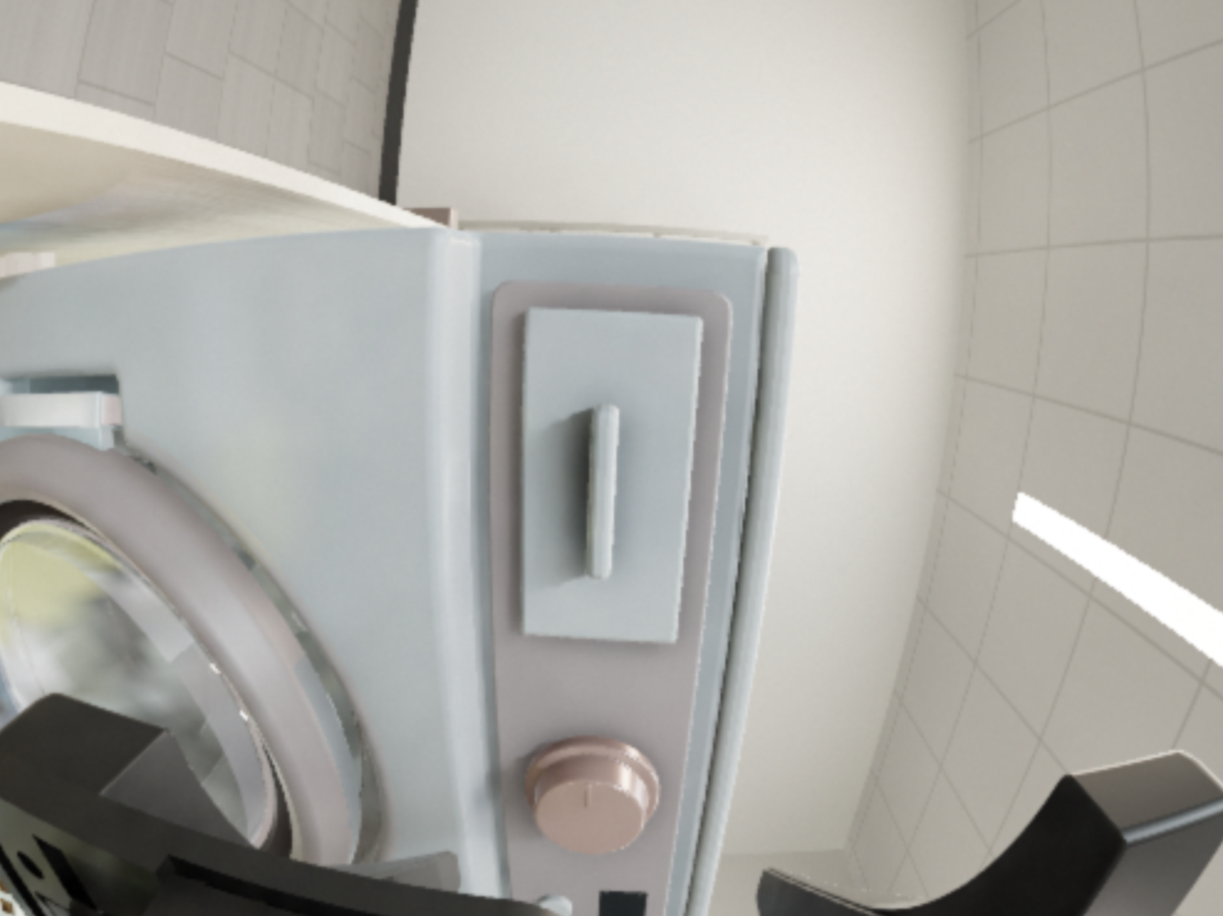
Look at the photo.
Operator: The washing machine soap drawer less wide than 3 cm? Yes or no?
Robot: no
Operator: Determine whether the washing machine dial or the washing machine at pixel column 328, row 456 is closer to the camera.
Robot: the washing machine
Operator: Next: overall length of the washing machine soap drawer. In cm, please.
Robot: 9.9 cm
